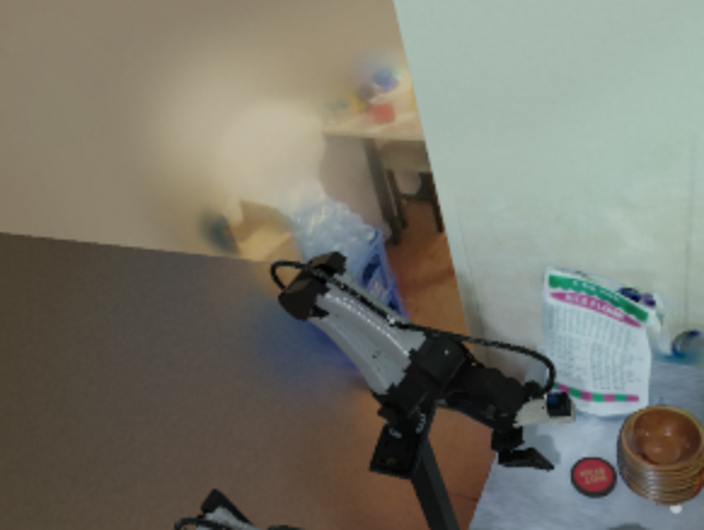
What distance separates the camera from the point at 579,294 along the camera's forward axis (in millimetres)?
1589

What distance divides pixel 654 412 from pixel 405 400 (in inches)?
15.25

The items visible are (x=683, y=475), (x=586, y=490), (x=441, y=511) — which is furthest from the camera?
(x=441, y=511)

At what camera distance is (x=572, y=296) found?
5.228 feet

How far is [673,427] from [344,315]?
53.1 cm

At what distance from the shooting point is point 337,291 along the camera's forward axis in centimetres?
145.4

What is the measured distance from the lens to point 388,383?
158.1 centimetres

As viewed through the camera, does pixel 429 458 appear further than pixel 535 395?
Yes

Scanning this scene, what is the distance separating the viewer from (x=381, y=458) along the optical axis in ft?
5.488

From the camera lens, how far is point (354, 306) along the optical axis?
4.758ft

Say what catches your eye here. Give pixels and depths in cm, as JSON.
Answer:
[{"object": "brown bowl", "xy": [647, 441], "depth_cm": 148.5}]

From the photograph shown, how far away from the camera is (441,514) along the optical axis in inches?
75.84

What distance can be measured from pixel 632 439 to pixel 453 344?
0.316 metres

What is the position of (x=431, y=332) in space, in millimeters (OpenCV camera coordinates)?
(116, 103, 1391)

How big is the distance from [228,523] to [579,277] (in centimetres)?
76.0

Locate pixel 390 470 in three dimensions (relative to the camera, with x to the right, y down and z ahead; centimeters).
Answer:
(6.7, 37.4, 166.3)

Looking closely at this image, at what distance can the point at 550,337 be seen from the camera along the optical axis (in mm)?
1636
